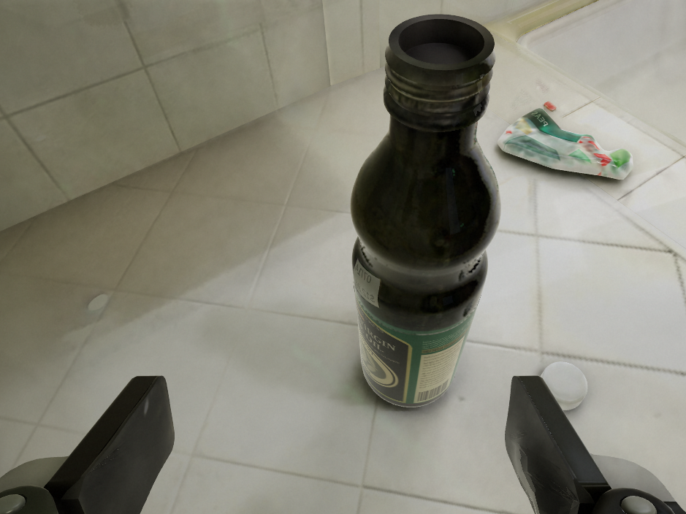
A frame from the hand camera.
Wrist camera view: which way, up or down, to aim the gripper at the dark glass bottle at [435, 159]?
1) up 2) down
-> 1) up
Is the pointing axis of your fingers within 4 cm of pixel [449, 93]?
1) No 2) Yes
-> 1) No
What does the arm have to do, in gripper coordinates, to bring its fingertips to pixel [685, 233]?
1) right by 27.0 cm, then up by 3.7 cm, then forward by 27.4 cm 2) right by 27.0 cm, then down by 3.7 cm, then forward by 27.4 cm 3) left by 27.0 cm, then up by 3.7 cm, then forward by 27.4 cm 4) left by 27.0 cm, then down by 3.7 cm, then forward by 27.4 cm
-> 2) right by 27.0 cm, then down by 3.7 cm, then forward by 27.4 cm
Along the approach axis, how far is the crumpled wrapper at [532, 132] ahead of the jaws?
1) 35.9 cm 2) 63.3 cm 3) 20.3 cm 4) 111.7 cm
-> 1) 35.9 cm
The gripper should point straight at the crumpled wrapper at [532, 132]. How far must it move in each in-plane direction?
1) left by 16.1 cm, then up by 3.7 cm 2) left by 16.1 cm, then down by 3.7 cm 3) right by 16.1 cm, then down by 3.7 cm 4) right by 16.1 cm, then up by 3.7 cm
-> 4) right by 16.1 cm, then up by 3.7 cm
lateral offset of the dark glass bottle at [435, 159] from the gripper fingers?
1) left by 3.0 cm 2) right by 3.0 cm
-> 2) right by 3.0 cm
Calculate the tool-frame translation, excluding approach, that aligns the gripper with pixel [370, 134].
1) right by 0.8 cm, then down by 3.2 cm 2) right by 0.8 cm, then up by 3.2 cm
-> 2) right by 0.8 cm, then up by 3.2 cm
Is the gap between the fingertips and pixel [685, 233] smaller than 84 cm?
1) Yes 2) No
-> 1) Yes
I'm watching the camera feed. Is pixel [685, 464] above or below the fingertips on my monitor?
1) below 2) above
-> 1) below
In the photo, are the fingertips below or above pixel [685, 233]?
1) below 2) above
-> 1) below
